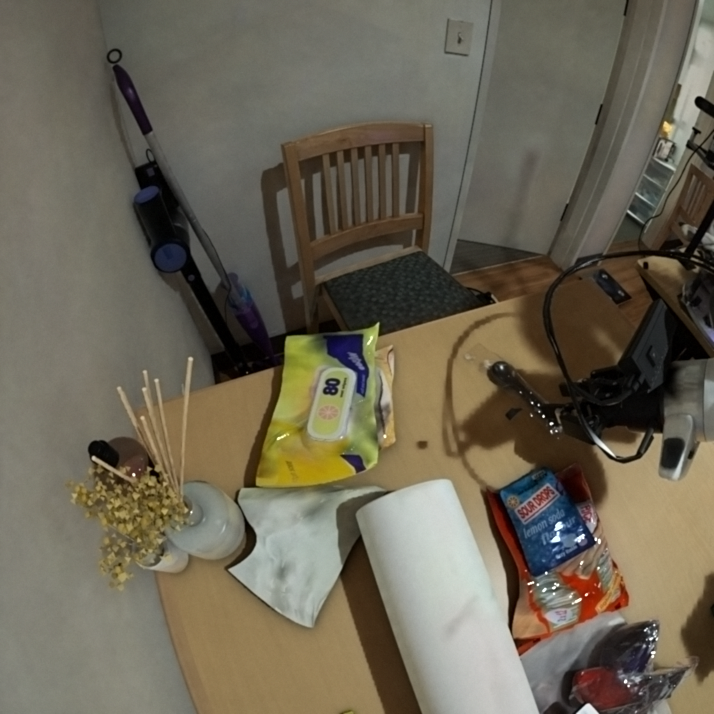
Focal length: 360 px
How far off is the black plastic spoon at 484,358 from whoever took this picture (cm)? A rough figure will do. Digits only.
52
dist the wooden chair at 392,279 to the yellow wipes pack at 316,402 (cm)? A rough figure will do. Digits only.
72
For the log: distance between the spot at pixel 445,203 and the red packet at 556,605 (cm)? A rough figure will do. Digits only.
124
